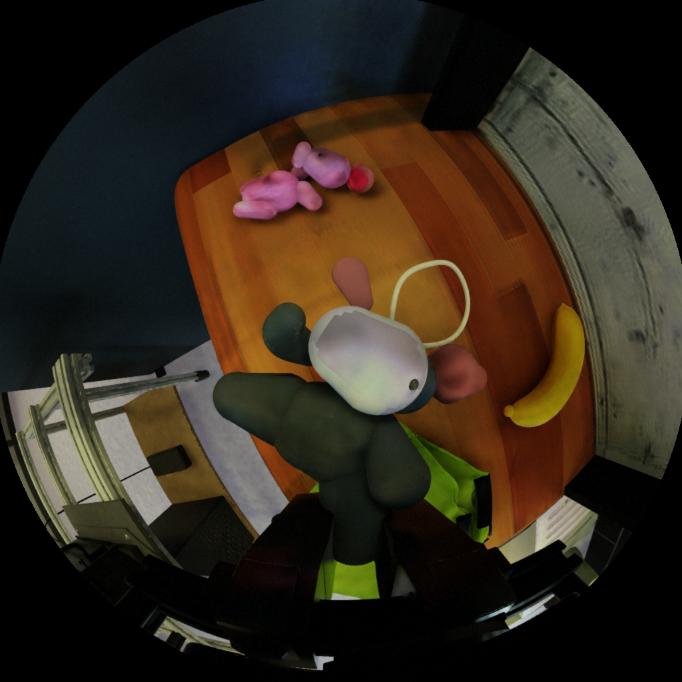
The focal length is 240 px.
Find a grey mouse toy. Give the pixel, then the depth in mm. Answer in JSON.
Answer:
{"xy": [324, 441], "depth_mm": 53}

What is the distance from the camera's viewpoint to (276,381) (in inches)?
2.56

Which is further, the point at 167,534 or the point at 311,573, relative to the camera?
the point at 167,534

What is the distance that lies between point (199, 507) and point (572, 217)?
2.564 ft

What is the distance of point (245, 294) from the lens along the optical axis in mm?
124

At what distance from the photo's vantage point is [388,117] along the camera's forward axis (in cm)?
12.8

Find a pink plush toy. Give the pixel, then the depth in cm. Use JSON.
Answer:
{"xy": [280, 193], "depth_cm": 10.6}

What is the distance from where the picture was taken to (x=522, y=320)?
12.3cm

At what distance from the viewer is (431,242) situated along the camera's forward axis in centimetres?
12.4

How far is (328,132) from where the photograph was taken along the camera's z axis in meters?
0.127

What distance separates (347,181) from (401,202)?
0.034 metres

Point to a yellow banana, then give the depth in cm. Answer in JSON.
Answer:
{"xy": [535, 415], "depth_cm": 9.9}

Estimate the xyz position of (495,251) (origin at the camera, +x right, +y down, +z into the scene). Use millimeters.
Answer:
(98, -57, 124)

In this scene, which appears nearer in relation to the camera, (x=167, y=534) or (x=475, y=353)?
(x=475, y=353)

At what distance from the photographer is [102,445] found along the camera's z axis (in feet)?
0.433

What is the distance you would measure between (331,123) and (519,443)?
0.264 m

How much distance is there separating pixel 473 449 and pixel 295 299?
13.6 cm

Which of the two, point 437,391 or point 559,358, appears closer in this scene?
point 437,391

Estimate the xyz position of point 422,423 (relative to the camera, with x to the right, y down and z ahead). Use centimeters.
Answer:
(4.5, 4.5, 12.1)

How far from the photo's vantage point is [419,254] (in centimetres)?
12.4
